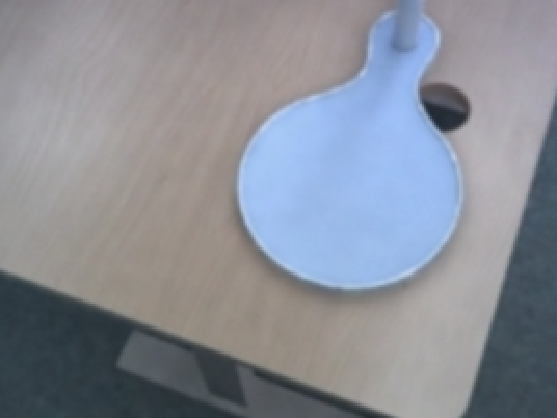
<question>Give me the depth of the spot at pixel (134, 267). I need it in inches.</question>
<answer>24.3 inches</answer>
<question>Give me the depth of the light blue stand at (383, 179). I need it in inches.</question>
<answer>24.9 inches</answer>
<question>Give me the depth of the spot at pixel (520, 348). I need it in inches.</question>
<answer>47.5 inches</answer>
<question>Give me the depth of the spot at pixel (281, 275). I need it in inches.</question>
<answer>24.0 inches</answer>
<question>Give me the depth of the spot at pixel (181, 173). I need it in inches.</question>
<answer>25.7 inches</answer>
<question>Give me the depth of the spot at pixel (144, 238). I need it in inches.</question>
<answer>24.7 inches</answer>
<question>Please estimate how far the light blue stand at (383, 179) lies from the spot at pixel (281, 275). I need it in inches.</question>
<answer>4.2 inches</answer>
